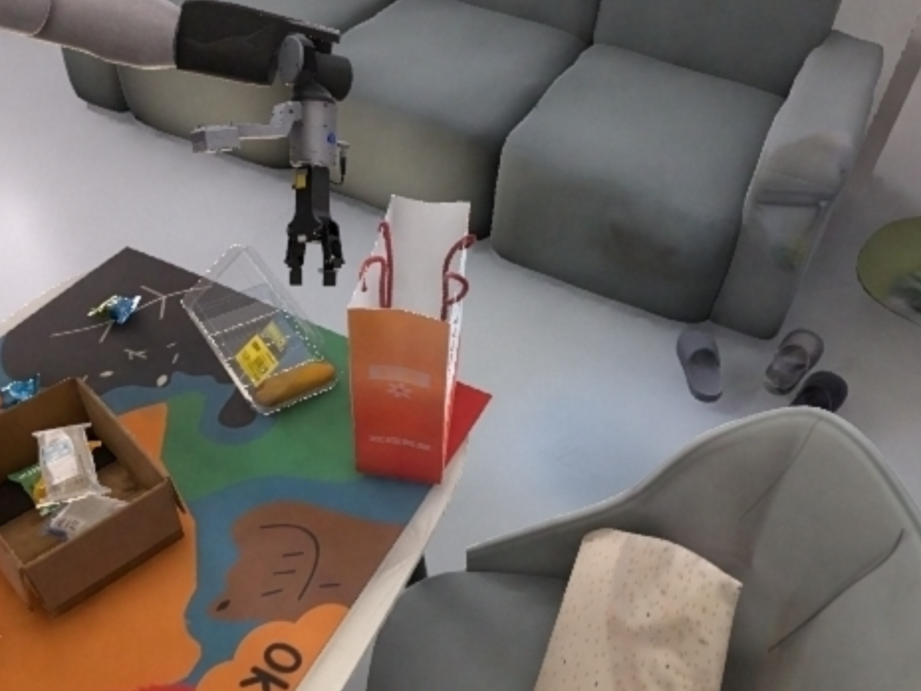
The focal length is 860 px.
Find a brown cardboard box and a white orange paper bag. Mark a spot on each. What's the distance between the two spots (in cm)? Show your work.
Brown cardboard box: at (94, 556), depth ≈ 82.4 cm
White orange paper bag: at (401, 314), depth ≈ 82.9 cm
Difference across the image ≈ 37.5 cm
Depth difference = 82.9 - 82.4 = 0.5 cm
Distance = √(difference across the image² + depth difference²) = √(37.5² + 0.5²) = 37.5 cm
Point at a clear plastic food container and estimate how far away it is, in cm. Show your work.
Position in the image: (255, 320)
Opposite edges: (218, 358), (299, 304)
Size in the image = √((299 - 218)² + (358 - 304)²) = 97 px
True size ≈ 11.8 cm
Depth = focal length · true size / size in the image = 860 · 11.8 / 97 = 104.6 cm
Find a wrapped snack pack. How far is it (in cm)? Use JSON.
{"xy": [76, 459], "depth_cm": 87.5}
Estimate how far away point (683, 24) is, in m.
2.497
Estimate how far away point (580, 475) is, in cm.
193.2
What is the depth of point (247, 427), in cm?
103.3
